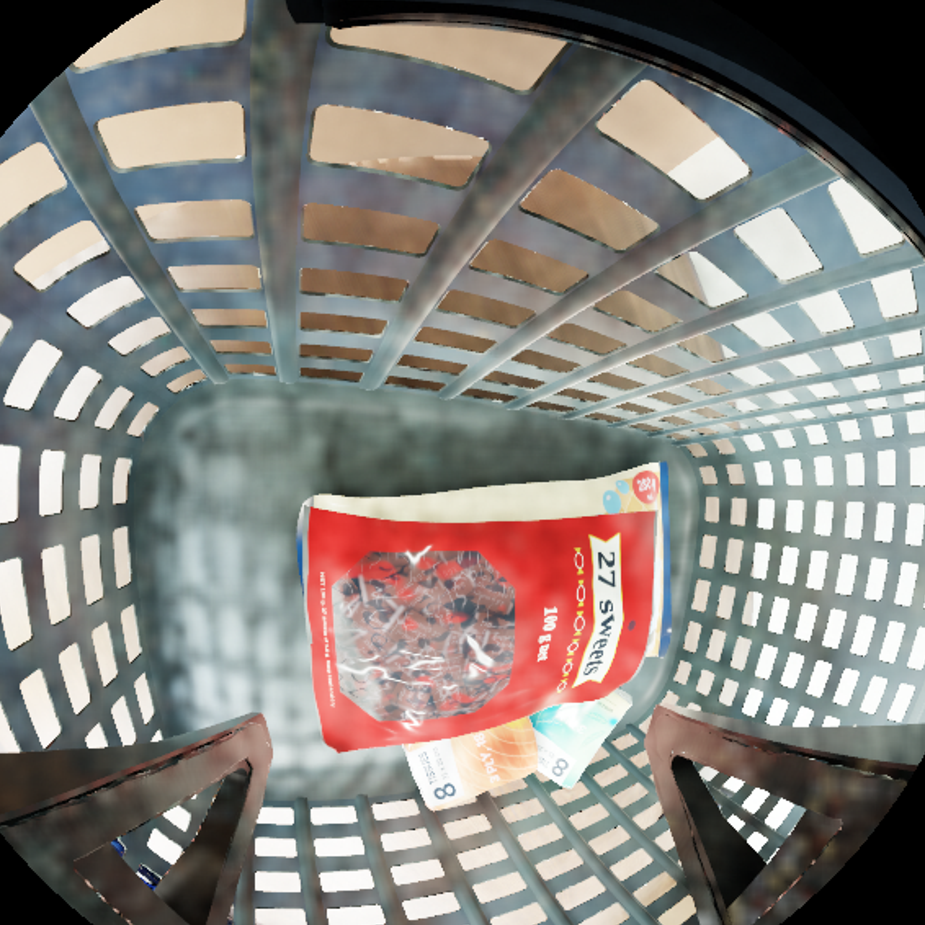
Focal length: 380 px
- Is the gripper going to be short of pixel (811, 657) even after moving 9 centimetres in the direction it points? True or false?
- false
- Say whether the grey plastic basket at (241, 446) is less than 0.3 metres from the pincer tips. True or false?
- true
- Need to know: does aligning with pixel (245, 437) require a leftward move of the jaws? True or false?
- true
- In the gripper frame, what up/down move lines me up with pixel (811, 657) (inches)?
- down: 2.1 inches
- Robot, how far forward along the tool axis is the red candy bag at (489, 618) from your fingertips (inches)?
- 2.9 inches
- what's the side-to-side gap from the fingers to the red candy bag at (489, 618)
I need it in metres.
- right: 0.014 metres
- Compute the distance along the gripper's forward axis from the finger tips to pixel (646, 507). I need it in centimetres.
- 13.0 centimetres
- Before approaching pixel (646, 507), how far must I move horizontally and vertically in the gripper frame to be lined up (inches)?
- right: 4.5 inches; up: 1.7 inches
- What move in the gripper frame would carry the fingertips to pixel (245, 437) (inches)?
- left: 3.7 inches; up: 3.1 inches; forward: 3.6 inches
